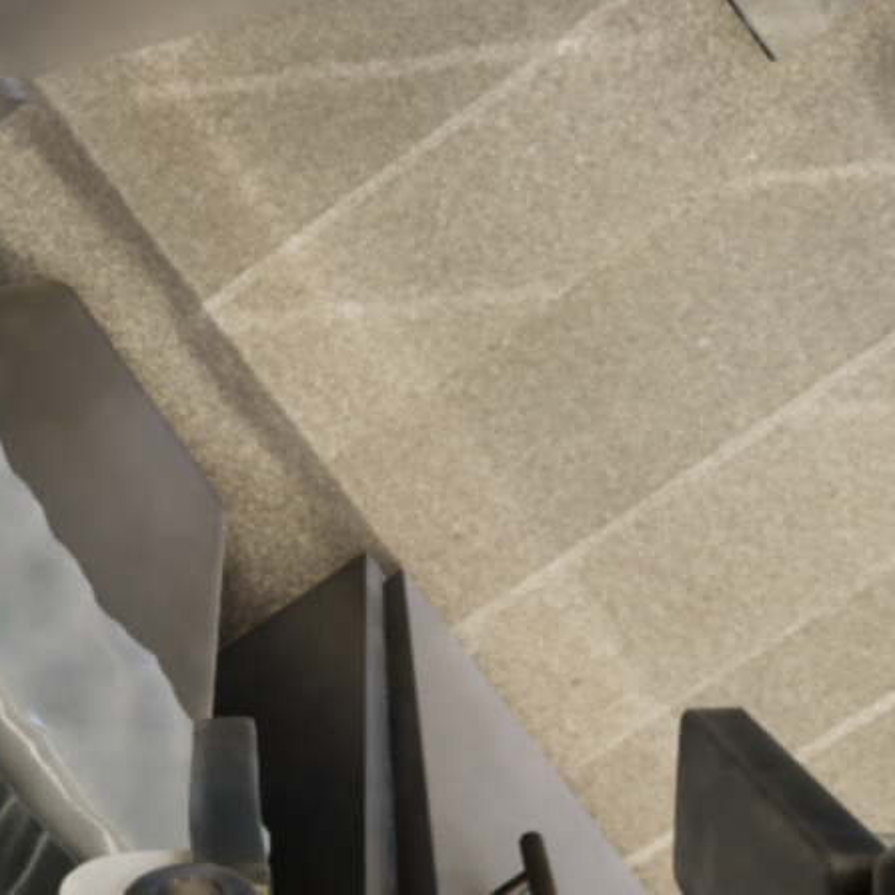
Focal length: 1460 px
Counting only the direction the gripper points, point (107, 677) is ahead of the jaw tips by 34.0cm.
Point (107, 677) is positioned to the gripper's left.
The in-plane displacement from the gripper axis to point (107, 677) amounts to 5.8cm left and 11.3cm down.
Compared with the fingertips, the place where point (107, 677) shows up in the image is higher.
